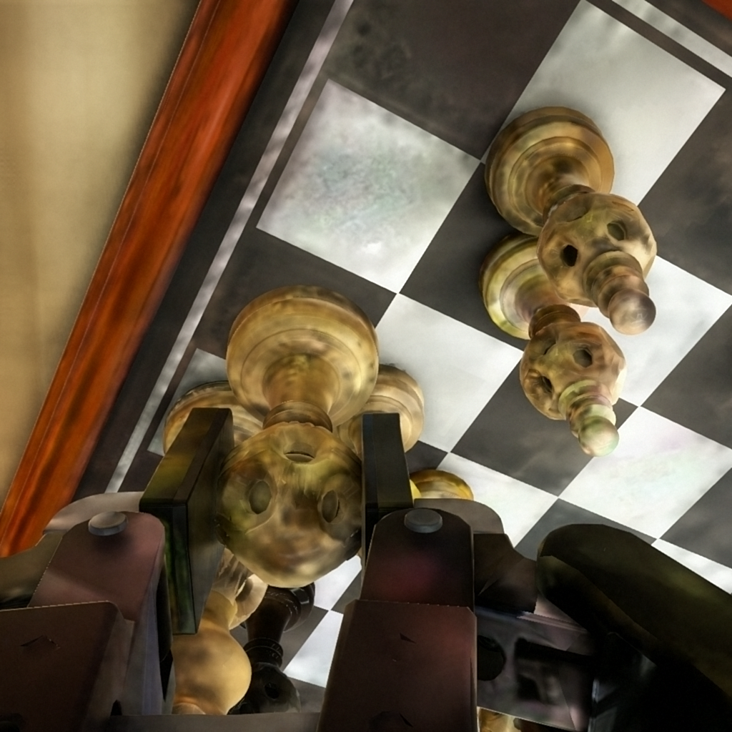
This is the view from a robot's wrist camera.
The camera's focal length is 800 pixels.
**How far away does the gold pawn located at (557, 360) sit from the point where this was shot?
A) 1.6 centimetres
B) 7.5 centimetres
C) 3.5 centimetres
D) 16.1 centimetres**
D) 16.1 centimetres

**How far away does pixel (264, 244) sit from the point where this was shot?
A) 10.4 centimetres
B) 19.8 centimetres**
B) 19.8 centimetres

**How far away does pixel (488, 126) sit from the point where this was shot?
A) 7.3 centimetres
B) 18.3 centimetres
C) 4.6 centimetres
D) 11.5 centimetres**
B) 18.3 centimetres

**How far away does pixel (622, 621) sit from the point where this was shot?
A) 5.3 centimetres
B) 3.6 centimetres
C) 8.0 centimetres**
C) 8.0 centimetres

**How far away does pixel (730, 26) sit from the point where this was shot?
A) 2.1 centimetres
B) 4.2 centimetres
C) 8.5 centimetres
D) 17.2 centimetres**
D) 17.2 centimetres

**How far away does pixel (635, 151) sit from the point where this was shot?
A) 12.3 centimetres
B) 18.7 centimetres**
B) 18.7 centimetres

